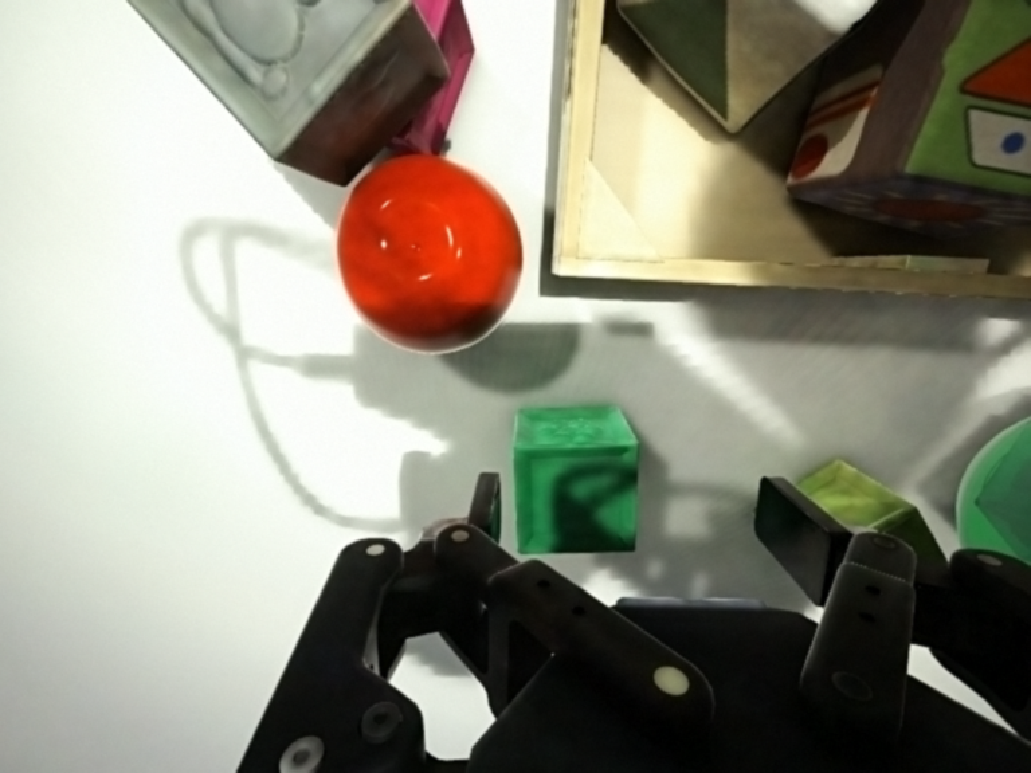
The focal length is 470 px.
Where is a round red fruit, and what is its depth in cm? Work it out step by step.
Position in the image: (446, 258)
Edge pixels: (430, 154), (430, 352)
Size in pixels = 352 − 154 = 198 px
Real size ≈ 7.2 cm
Distance = focal length × real size / size in pixels = 470 × 7.2 / 198 = 17.1 cm
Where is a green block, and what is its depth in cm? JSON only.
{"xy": [553, 511], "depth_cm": 21.3}
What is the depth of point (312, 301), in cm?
24.3
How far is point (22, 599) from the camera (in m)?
0.293
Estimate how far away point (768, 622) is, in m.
0.088
